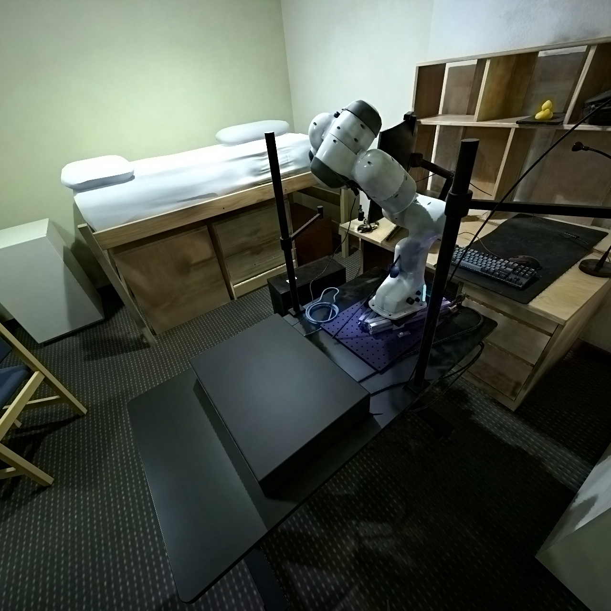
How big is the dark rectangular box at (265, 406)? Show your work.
Actual size ≈ 35.5 cm
Endpoints: (226, 429), (338, 365)
Size in the image = √((338 − 226)² + (429 − 365)²) = 129 px
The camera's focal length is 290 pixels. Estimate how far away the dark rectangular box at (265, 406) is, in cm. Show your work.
Distance = focal length × actual size ÷ size in the image = 290 × 35.5 ÷ 129 = 79.8 cm
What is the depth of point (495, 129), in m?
1.626
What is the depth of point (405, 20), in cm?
183.2
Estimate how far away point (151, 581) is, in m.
1.153
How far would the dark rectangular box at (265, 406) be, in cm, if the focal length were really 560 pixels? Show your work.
Distance = focal length × actual size ÷ size in the image = 560 × 35.5 ÷ 129 = 154.1 cm
